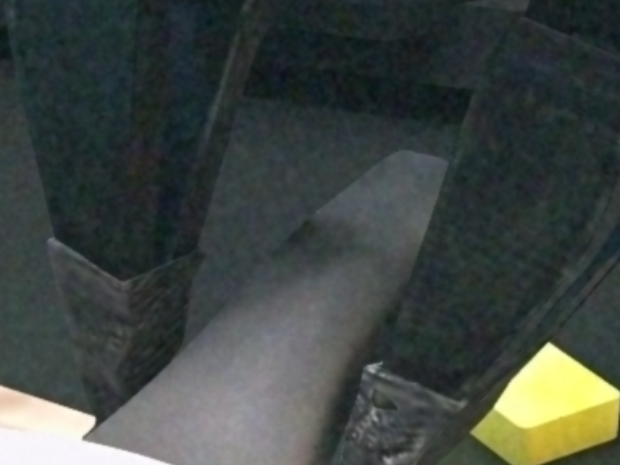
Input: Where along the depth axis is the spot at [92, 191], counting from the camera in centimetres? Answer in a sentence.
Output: The scene depth at the spot at [92, 191] is 30.0 cm.
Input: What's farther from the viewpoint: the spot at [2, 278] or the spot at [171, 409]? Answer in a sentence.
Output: Of the spot at [2, 278] and the spot at [171, 409], the one with the larger depth is the spot at [2, 278].
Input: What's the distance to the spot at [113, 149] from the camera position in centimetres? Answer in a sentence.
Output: The spot at [113, 149] appears at a camera distance of 29.5 cm.
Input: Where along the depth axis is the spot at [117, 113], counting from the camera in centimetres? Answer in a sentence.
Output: The spot at [117, 113] is at a depth of 29.3 cm.
